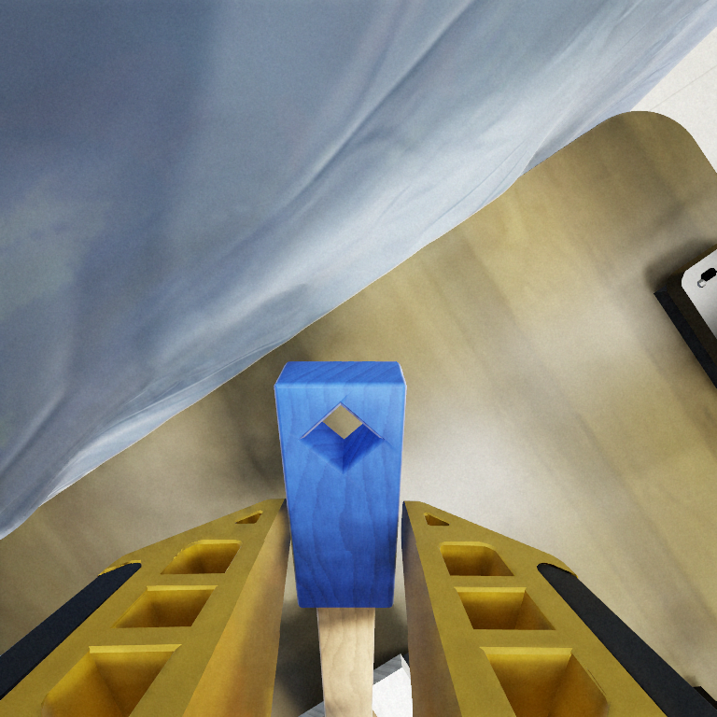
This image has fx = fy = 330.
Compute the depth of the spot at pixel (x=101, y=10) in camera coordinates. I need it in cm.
Approximately 1.5 cm
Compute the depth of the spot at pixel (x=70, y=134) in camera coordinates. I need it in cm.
Approximately 1.7 cm
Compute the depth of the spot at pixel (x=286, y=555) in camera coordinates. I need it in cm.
Approximately 8.3 cm
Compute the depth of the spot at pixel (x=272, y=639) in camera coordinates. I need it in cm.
Approximately 6.8 cm
